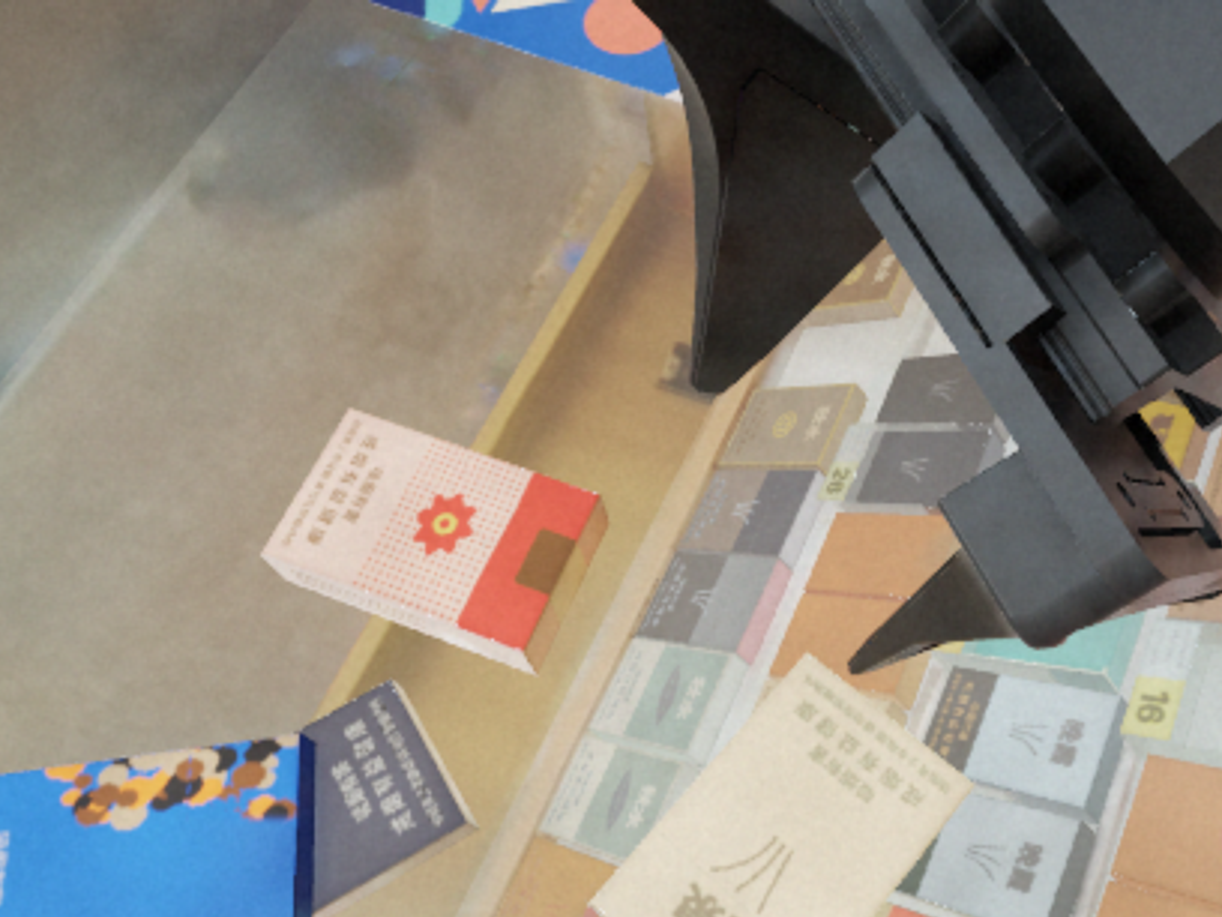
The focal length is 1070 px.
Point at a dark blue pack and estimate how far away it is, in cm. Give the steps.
Location: (378, 807)
Opposite edges: (310, 722), (396, 877)
Size in the image = sqrt((396 - 310)**2 + (877 - 722)**2) = 177 px
True size ~ 5.0 cm
Distance = focal length * true size / size in the image = 1070 * 5.0 / 177 = 30.2 cm
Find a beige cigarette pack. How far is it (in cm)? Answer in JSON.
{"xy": [777, 876], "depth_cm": 27.7}
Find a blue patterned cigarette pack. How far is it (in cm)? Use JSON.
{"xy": [121, 876], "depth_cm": 27.1}
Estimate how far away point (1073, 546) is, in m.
0.116
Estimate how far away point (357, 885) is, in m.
0.281
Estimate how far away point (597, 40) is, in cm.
41.0
